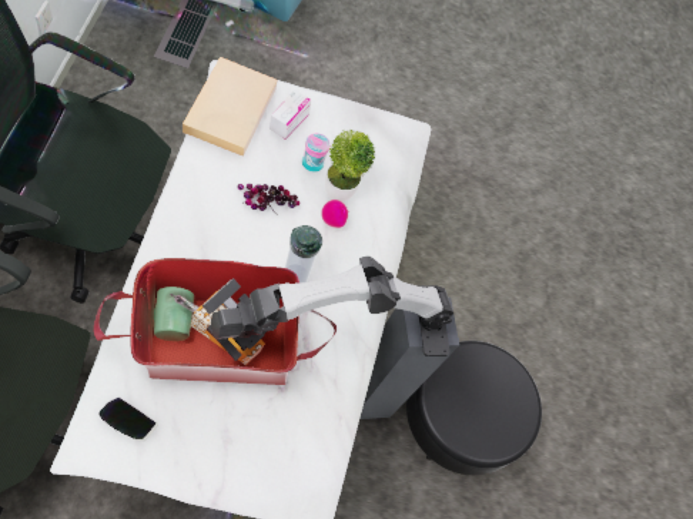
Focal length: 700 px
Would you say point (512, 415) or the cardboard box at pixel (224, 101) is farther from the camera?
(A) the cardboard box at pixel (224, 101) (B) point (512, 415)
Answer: (B)
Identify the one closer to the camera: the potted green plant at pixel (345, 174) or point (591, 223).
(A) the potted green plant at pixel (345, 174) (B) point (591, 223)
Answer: (A)
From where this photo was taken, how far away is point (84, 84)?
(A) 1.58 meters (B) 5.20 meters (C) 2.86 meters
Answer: (C)
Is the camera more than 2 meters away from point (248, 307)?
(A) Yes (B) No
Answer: (B)
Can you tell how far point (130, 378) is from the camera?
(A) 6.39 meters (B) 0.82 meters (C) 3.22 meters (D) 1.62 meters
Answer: (D)
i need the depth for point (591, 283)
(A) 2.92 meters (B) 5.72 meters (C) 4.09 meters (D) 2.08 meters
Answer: (A)
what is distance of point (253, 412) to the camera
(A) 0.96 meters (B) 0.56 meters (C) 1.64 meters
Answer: (C)
